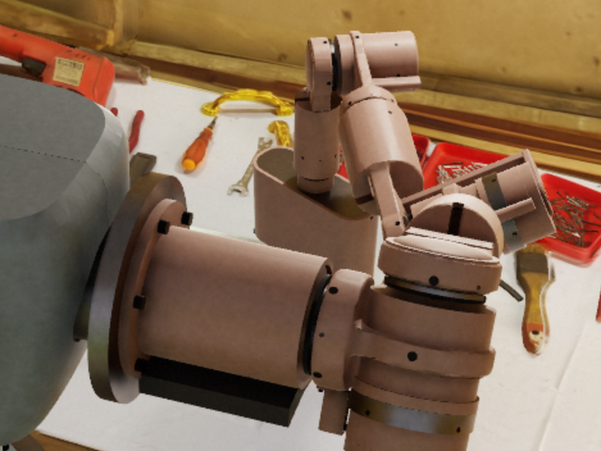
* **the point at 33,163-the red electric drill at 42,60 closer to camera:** point at 33,163
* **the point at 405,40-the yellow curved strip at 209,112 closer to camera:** point at 405,40
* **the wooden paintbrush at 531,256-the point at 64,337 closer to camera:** point at 64,337
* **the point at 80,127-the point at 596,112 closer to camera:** point at 80,127
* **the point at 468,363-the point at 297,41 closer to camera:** point at 468,363
